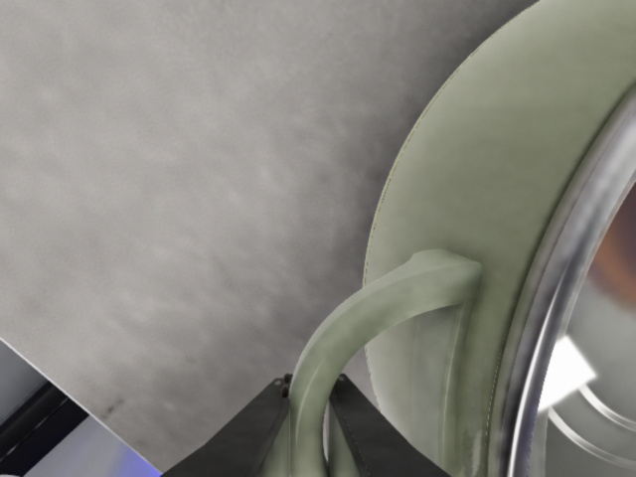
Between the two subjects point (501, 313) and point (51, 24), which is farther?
point (51, 24)

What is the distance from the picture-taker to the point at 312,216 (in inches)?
10.85

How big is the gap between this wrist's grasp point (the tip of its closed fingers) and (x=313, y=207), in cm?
14.9

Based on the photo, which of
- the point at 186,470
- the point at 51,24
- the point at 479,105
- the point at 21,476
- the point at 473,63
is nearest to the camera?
the point at 186,470

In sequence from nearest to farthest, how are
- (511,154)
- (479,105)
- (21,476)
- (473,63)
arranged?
1. (511,154)
2. (479,105)
3. (473,63)
4. (21,476)

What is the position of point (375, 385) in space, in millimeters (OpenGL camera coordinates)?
(20, -52, -203)

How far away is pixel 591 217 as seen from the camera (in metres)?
0.094

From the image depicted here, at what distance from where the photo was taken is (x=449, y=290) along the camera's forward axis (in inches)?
4.60

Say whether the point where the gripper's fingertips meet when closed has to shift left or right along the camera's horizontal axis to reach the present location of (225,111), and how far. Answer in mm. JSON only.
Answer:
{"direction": "left", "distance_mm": 40}

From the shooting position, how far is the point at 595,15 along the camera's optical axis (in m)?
0.129

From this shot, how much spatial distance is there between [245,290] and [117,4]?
140 mm

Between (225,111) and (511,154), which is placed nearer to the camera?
(511,154)

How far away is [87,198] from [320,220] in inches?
4.25

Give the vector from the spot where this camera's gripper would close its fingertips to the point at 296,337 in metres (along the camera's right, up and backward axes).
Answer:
(-0.009, -0.012, -0.154)

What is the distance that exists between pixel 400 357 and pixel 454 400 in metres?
0.036

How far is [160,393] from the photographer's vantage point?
0.946ft

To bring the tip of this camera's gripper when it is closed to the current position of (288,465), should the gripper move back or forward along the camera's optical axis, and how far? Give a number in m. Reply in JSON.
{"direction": "back", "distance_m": 0.019}

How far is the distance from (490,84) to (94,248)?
195 millimetres

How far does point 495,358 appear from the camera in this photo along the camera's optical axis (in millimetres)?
109

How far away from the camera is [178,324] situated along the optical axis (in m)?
0.281

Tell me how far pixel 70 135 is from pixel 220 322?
4.36 inches

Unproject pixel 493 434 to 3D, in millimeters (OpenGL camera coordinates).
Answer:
(33, -37, -109)

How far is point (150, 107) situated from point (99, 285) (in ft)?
0.287

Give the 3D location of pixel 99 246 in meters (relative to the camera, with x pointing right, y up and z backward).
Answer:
(-0.102, -0.004, -0.269)

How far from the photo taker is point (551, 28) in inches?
5.72

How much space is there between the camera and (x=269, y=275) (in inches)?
11.03

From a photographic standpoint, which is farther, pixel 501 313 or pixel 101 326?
pixel 101 326
